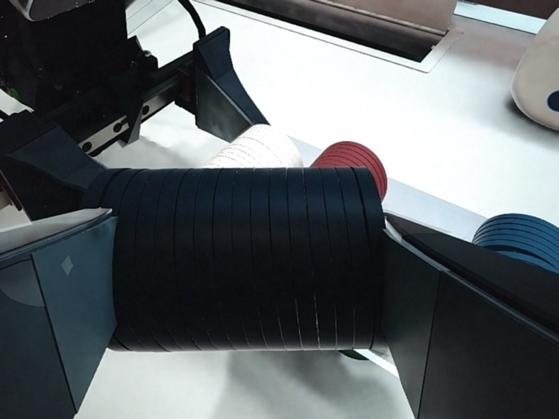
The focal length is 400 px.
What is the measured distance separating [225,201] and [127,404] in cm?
16.8

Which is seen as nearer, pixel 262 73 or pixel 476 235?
pixel 476 235

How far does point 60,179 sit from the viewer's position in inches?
6.66

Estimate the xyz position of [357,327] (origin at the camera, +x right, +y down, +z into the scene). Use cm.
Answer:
(1.4, 2.1, 7.1)

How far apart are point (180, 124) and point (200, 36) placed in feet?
0.373

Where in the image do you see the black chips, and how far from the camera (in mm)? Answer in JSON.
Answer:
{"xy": [240, 224], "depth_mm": 69}

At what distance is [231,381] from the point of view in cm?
20.0

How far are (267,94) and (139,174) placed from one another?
31.1cm

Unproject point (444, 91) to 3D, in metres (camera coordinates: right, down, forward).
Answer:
(0.157, -0.113, 0.378)

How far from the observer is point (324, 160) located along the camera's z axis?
18.3cm

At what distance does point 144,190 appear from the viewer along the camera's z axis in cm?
7.3

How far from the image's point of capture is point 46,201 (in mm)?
189

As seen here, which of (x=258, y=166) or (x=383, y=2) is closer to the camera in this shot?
(x=258, y=166)

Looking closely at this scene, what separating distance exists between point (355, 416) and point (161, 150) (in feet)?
0.770

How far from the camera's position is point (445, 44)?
0.437m

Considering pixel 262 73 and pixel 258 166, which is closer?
pixel 258 166

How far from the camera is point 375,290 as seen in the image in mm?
68

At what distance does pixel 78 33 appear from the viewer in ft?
0.624
